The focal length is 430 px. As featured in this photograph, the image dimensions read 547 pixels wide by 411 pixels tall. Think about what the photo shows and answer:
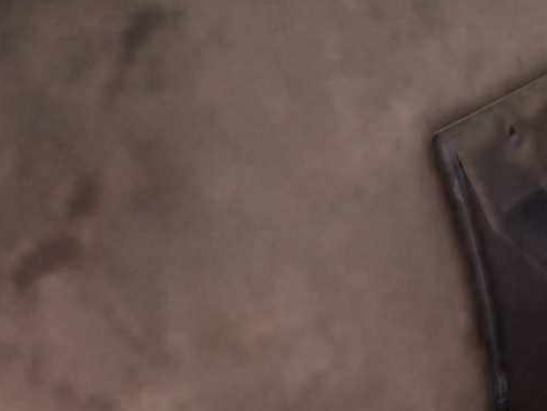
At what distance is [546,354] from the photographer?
13.3cm

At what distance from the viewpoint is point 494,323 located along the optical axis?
15.4 centimetres

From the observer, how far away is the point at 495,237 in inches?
5.63

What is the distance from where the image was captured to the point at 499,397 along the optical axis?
160mm

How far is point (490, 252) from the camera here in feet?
0.484

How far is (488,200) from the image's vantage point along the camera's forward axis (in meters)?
0.144

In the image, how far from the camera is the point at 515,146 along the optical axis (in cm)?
15.0

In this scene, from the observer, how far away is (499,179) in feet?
0.481
